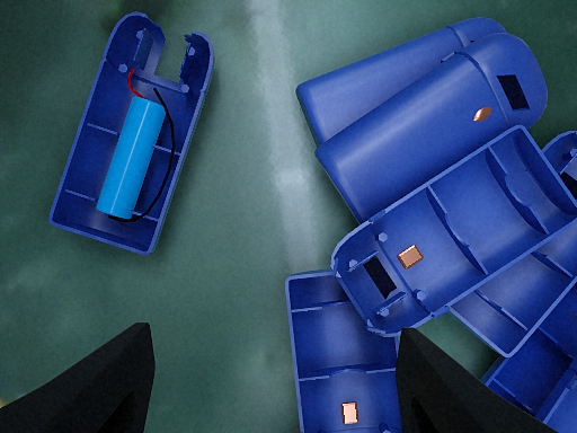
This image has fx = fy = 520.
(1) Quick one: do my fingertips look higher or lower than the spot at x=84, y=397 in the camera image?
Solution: In the camera image, the fingertips appear higher than the spot at x=84, y=397.
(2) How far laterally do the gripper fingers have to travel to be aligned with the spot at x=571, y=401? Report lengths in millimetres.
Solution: For the spot at x=571, y=401: 114 millimetres to the right.
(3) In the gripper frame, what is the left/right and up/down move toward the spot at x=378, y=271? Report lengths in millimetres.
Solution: To center the spot at x=378, y=271 on the tool axis, the gripper moves 38 millimetres to the right and 35 millimetres down.
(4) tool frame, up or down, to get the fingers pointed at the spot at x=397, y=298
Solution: For pointing at the spot at x=397, y=298, the required vertical shift in gripper coordinates is down.
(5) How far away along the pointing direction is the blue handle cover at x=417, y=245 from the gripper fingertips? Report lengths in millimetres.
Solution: The blue handle cover at x=417, y=245 is 89 millimetres ahead.
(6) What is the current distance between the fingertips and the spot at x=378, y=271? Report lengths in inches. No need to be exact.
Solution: 4 inches, roughly.
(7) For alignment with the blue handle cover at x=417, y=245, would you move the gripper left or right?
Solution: Should be right.
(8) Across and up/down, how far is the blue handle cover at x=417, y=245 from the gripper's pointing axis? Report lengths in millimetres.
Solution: Aligning the claw with the blue handle cover at x=417, y=245 in the tool frame takes 54 millimetres to the right and 26 millimetres down.
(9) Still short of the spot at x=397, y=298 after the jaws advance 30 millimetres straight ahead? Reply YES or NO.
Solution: YES
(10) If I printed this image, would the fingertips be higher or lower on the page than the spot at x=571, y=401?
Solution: The fingertips are higher in the image.
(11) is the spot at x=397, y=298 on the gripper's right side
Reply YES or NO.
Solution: YES
